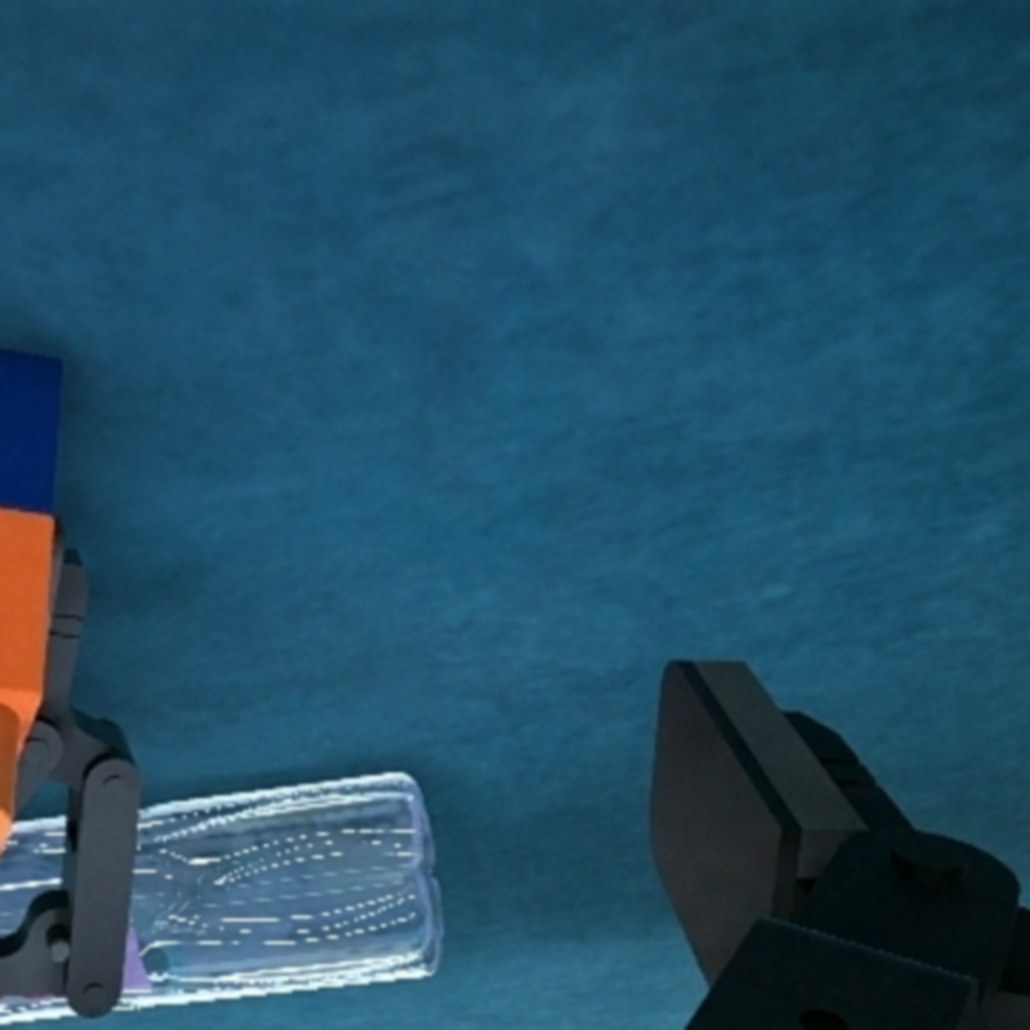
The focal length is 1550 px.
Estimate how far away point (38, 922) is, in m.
0.336
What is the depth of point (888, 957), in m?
0.089
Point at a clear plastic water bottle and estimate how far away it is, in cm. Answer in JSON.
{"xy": [341, 865], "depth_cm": 42.6}
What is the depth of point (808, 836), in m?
0.116
